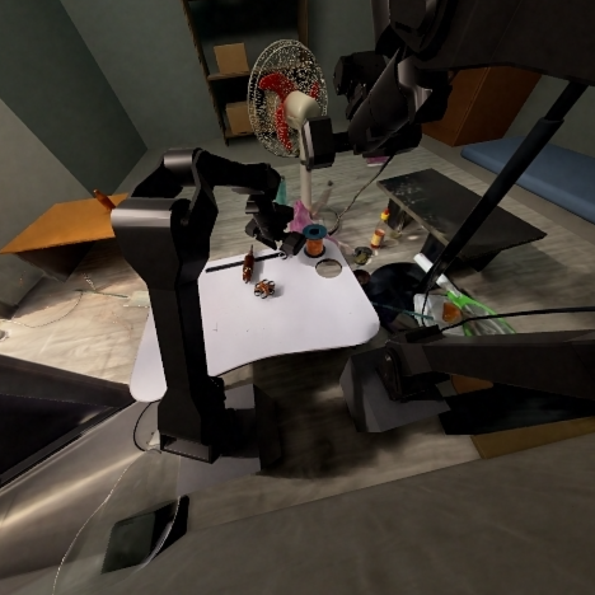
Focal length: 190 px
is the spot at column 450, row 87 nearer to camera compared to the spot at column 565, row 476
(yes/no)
yes
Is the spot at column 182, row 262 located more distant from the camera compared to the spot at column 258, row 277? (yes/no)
no
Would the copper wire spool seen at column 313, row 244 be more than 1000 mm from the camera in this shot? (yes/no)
no
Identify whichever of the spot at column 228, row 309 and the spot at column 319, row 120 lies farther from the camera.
the spot at column 228, row 309
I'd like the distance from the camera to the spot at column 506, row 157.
about 1273 mm
